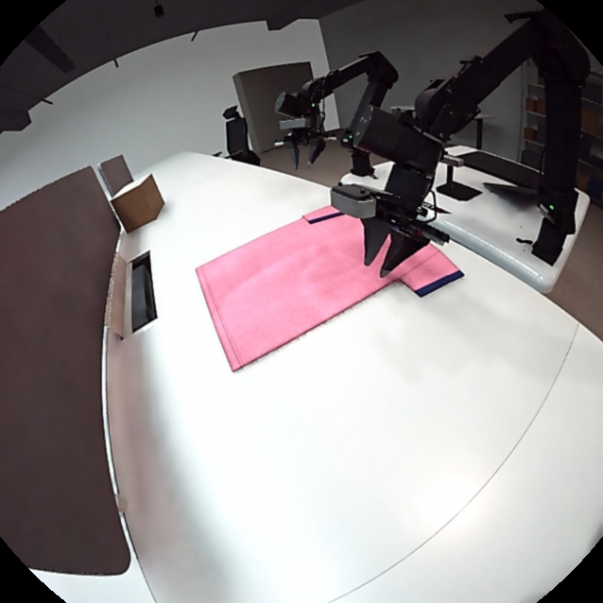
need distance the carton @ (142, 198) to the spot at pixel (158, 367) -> roughly 0.793 metres
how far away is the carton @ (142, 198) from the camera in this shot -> roughly 0.844 metres
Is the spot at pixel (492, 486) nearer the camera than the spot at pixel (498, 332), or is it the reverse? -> the spot at pixel (492, 486)
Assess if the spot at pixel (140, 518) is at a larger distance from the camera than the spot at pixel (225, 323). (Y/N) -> N
